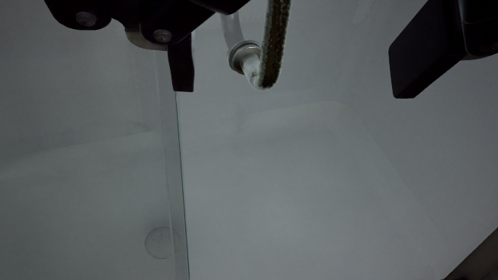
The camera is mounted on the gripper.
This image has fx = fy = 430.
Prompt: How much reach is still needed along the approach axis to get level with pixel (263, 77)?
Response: ~164 mm.

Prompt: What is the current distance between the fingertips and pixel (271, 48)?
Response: ~166 mm.

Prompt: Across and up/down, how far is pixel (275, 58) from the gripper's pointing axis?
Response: 22 mm to the right, 88 mm up.

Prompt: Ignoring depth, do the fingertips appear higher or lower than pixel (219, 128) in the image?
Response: Higher.

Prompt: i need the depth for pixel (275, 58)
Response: ~332 mm.

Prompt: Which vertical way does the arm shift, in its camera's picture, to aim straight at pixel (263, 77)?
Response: Up.

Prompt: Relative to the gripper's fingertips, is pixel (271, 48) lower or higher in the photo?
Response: Higher.

